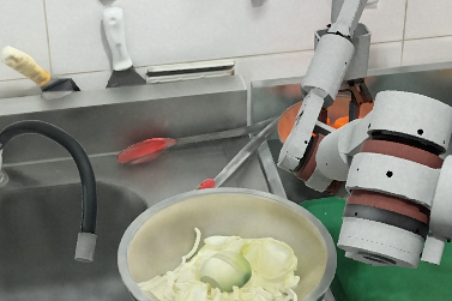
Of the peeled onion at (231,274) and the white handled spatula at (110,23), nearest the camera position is the peeled onion.
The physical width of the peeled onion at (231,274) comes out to 7 centimetres.
